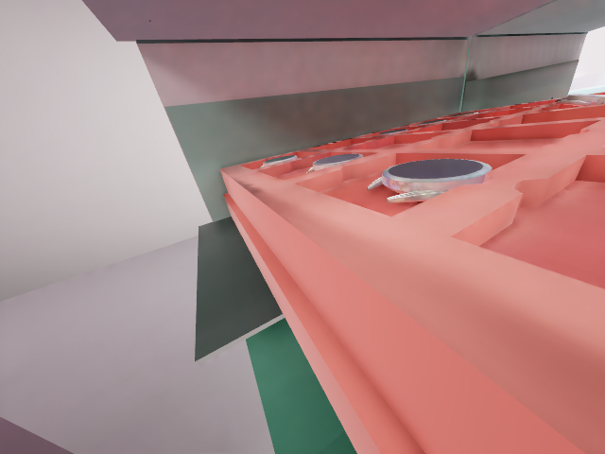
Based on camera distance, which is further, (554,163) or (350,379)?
(554,163)

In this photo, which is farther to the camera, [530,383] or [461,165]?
[461,165]

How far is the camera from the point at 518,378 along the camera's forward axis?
2.2 centimetres

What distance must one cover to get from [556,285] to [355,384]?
49 millimetres

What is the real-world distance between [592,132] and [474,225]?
0.446 feet

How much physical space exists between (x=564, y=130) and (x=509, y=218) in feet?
0.55

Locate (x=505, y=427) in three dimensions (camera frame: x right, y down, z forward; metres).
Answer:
(0.024, 0.023, 0.022)

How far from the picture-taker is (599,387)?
2.0cm

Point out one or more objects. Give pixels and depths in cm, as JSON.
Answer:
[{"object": "red tray", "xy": [360, 403], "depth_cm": 5.0}]

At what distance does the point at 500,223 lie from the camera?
0.06m

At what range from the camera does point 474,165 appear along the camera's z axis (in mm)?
89

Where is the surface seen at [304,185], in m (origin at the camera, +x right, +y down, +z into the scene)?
(0.002, -0.027, 0.124)

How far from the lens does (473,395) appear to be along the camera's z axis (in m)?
0.03

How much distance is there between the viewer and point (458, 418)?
0.093 feet

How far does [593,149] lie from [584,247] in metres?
0.07

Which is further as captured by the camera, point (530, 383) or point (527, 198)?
point (527, 198)

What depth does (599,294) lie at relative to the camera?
0.092 ft

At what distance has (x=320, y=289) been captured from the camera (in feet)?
0.21
